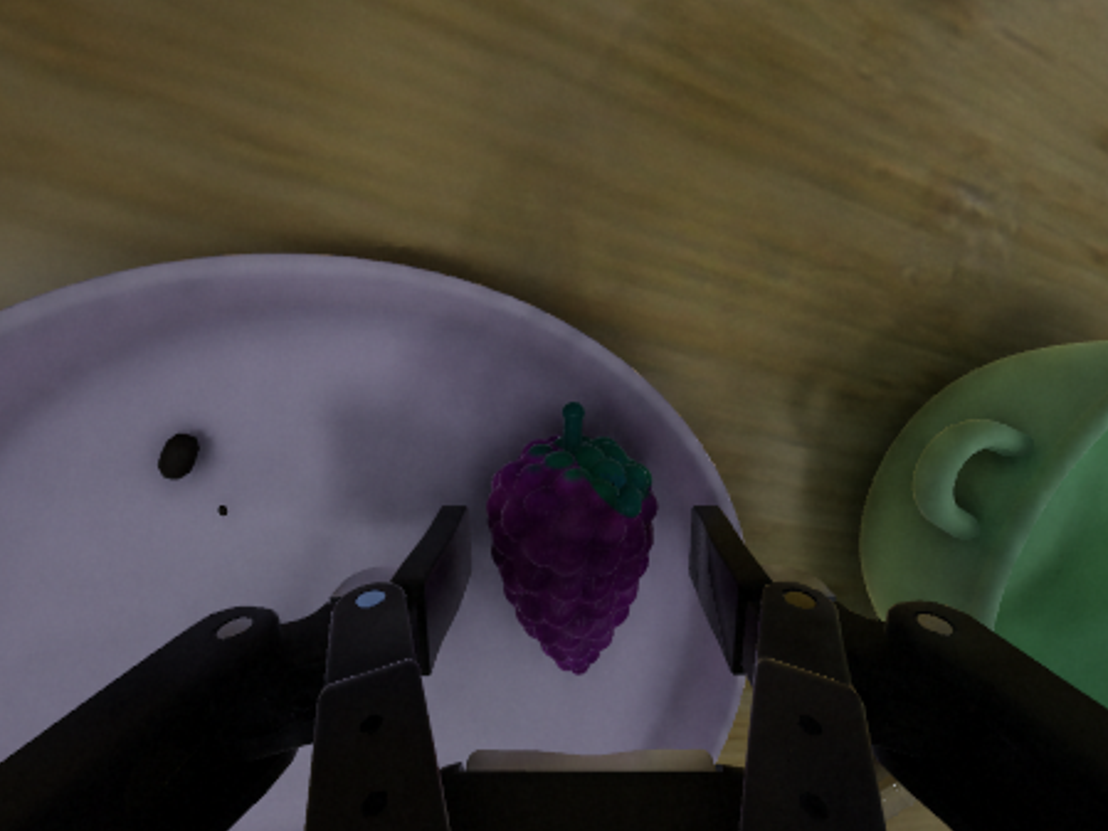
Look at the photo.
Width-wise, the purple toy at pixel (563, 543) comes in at 5.2 centimetres.
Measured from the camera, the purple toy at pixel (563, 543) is 9.8 centimetres away.
